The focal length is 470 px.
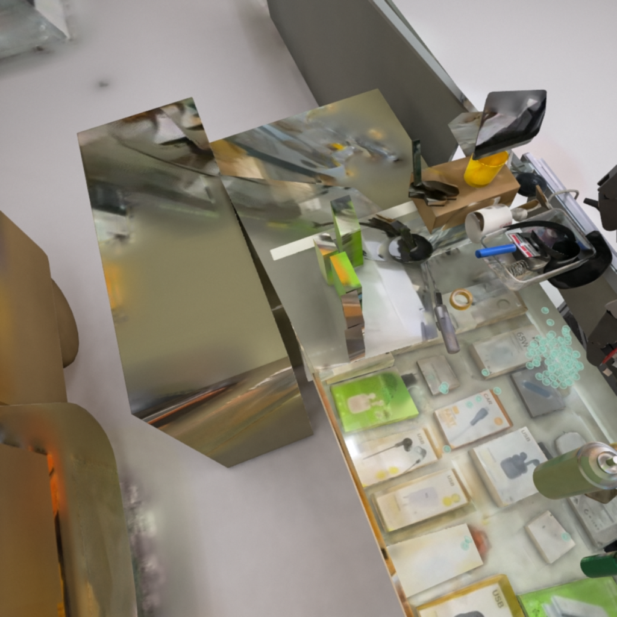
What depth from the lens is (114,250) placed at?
1.063 metres

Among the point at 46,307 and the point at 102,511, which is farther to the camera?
the point at 46,307

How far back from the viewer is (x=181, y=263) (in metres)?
1.035

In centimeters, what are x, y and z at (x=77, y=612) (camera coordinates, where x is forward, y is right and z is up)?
(105.6, -52.1, -68.5)

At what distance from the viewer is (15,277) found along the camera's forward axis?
1388 mm

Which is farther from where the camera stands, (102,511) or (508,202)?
(102,511)

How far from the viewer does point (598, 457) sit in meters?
0.611

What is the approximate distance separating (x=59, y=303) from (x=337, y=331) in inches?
52.71

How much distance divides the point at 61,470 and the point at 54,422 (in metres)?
0.132

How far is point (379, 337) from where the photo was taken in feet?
2.961

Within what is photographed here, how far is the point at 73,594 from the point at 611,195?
134.3 centimetres

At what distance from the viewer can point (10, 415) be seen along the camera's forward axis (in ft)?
3.520

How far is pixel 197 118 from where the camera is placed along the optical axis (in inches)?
48.35

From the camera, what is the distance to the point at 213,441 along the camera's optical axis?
1.266m

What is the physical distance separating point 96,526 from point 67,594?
23.5 centimetres

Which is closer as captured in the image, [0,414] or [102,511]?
[0,414]

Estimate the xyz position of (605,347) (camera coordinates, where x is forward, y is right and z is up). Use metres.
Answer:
(0.782, 0.495, -0.066)
